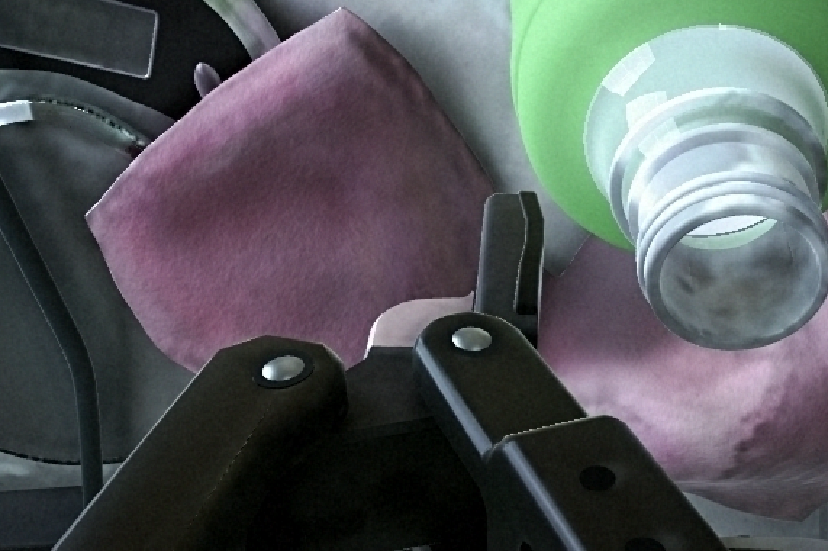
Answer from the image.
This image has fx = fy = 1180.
How do I reposition the tool tip sideways and up or down so it's aimed at the point at x=279, y=253?
[1] right by 100 mm, then down by 78 mm [2] left by 100 mm, then down by 78 mm [3] right by 100 mm, then up by 78 mm [4] left by 100 mm, then up by 78 mm
[2] left by 100 mm, then down by 78 mm
Distance the end effector must still advance to come level with the green bottle at x=717, y=18?
[1] 30 mm [2] 18 mm
[1] 30 mm
which direction should the robot hand go, and how much, to face the point at x=798, y=351 straight on
[1] left by 53 mm, then up by 108 mm [2] left by 53 mm, then down by 108 mm [3] right by 53 mm, then up by 108 mm [4] right by 53 mm, then down by 108 mm
[4] right by 53 mm, then down by 108 mm
